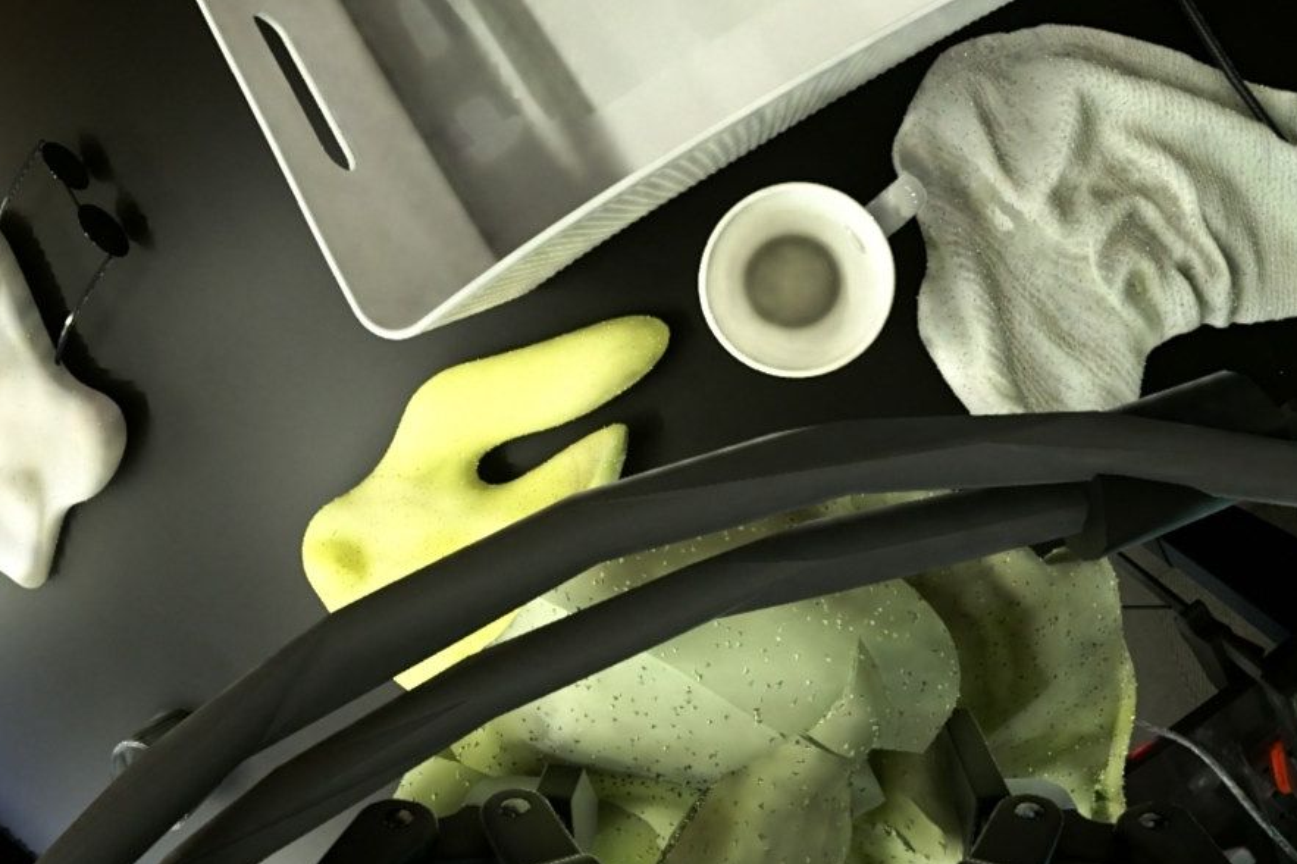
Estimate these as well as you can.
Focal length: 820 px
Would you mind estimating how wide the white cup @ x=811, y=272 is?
8.0 centimetres

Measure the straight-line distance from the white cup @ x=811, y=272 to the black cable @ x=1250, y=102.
29.1 centimetres

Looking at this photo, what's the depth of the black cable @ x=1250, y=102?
39.1 centimetres

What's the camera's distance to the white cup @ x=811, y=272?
43.7 centimetres

